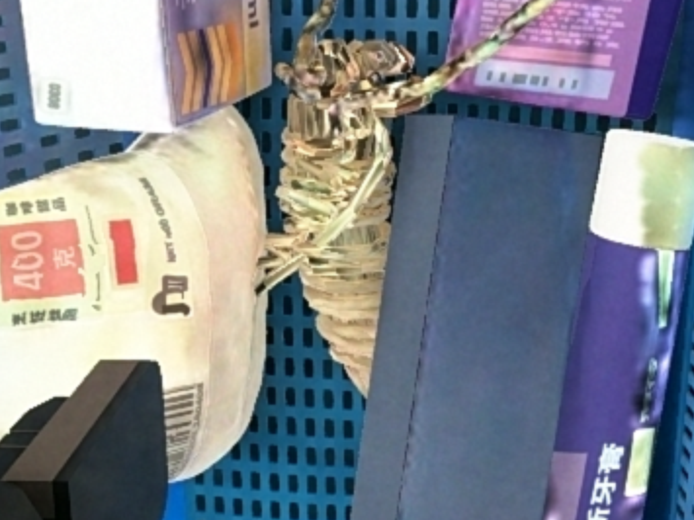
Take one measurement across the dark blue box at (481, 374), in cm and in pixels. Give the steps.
Actual size ≈ 6.2 cm
Edges: (373, 359), (562, 386)
Apparent size = √((562 - 373)² + (386 - 359)²) = 191 px
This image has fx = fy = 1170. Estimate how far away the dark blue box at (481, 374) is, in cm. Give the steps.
Distance = focal length × actual size / apparent size = 1170 × 6.2 / 191 = 38.0 cm
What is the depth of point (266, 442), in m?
0.444
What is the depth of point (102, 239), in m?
0.332
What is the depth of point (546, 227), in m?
0.358
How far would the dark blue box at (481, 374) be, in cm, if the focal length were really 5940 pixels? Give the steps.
Distance = focal length × actual size / apparent size = 5940 × 6.2 / 191 = 192.8 cm
